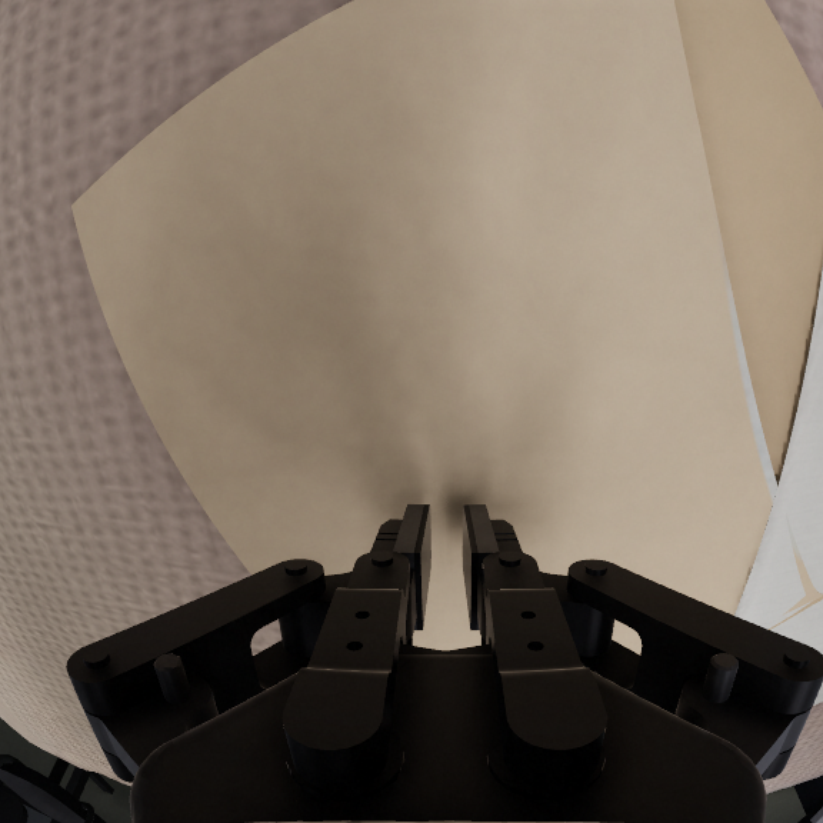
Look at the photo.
remaining fingertip advance to the point at (50, 455) in centimetres? Answer in a sentence.
Along the gripper's pointing direction, the point at (50, 455) lies ahead of the fingertips by 1.9 centimetres.
Based on the wrist camera, what up or down move of the end effector aligns it with the point at (50, 455) in centimetres? Answer in a sentence.
In the tool frame, the up-or-down offset from the tool line to the point at (50, 455) is 2.0 centimetres up.
What's the distance from my viewpoint to the point at (116, 339) in centimetres? Answer in a sentence.
The distance between the lens and the point at (116, 339) is 13.7 centimetres.
Relative to the gripper's current aim, how far over and up or down is the point at (116, 339) in centimetres? Answer in a sentence.
For the TCP to aim directly at the point at (116, 339), the required in-plane correction is 10.7 centimetres left and 6.3 centimetres up.
I want to know the distance between the gripper fingertips and the point at (132, 400). In centimetres, please. Answer in a sentence.
The point at (132, 400) is located 11.6 centimetres from the end effector's fingertips.
